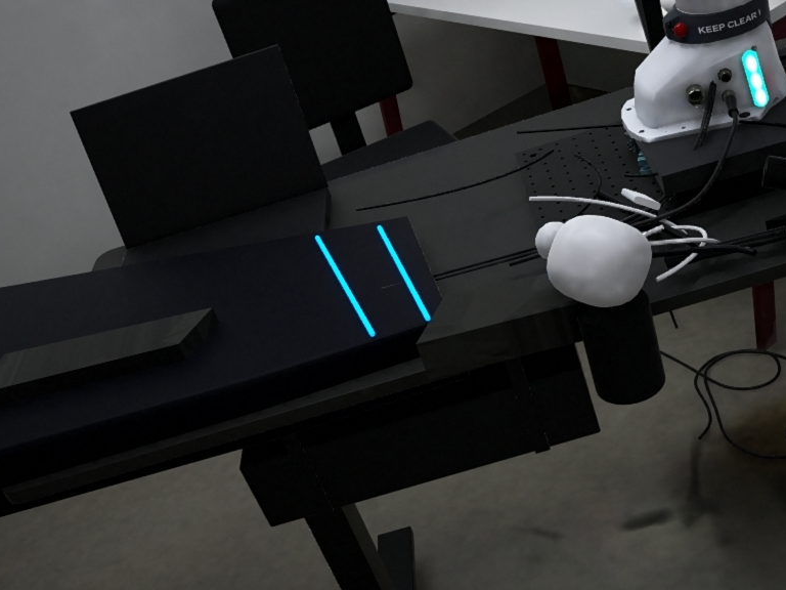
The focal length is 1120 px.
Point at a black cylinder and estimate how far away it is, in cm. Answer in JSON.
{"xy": [629, 343], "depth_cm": 118.8}
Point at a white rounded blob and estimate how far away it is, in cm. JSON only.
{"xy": [585, 265], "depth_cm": 111.2}
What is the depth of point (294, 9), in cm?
270.3
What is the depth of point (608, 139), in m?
1.61
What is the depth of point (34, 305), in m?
1.63
